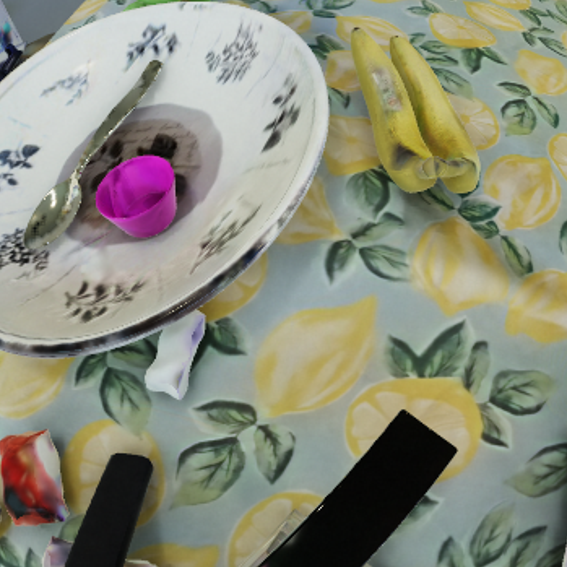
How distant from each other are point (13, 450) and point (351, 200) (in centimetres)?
28.3

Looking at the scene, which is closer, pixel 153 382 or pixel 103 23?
pixel 153 382

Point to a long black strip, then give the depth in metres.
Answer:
(294, 564), 0.104 metres

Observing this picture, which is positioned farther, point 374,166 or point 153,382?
point 374,166

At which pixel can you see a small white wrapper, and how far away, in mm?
(171,371), 244 mm

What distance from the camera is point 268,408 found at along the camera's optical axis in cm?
25.2

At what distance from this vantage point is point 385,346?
260 millimetres

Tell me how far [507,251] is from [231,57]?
28.0 centimetres

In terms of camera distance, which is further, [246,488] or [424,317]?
[424,317]

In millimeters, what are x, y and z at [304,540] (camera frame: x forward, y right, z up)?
(107, 5, -73)

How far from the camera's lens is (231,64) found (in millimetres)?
338

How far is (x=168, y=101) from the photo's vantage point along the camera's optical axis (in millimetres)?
356

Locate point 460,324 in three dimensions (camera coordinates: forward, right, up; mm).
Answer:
(261, 114, -29)

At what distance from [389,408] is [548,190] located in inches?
8.58

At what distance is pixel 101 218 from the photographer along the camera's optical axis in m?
0.310

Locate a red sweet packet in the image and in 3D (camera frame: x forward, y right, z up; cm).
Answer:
(26, 454), at (21.6, -15.5, -10.8)

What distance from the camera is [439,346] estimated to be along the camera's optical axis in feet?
0.836

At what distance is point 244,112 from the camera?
1.070 ft

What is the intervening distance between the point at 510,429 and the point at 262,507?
15.4cm

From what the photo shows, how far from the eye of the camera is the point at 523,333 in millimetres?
250
